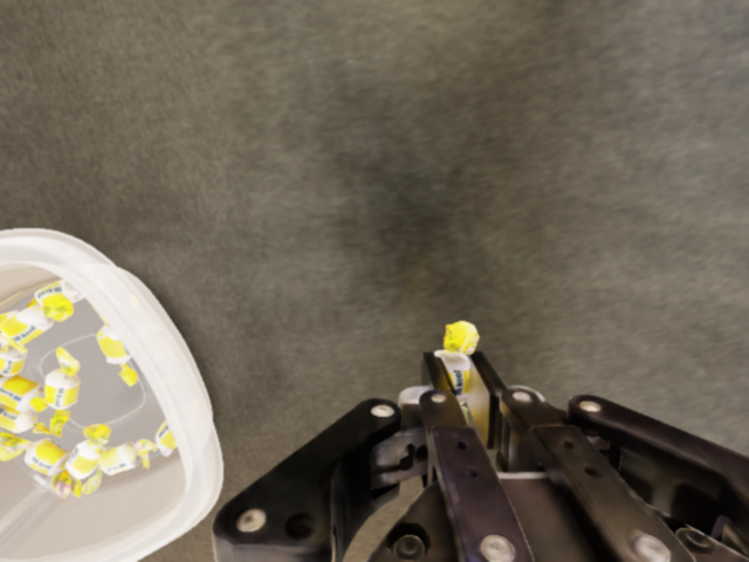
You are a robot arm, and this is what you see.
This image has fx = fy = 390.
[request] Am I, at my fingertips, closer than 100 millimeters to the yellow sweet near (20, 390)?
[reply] No.
